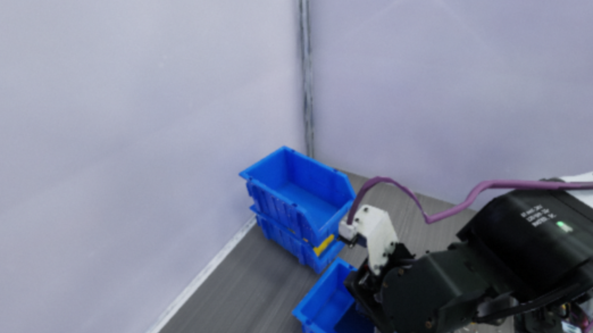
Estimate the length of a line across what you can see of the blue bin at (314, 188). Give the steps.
Real size ≈ 17.5 cm
Edges: (275, 219), (315, 160)
Size in the image = √((315 − 275)² + (219 − 160)²) = 71 px
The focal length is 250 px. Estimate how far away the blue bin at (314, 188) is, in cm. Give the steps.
Distance from the camera = focal length × real size / size in the image = 250 × 17.5 / 71 = 61.6 cm
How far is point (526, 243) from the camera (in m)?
0.18
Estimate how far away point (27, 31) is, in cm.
28.2
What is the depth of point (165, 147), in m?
0.47
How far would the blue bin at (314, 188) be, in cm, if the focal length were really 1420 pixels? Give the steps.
Distance from the camera = focal length × real size / size in the image = 1420 × 17.5 / 71 = 350.0 cm
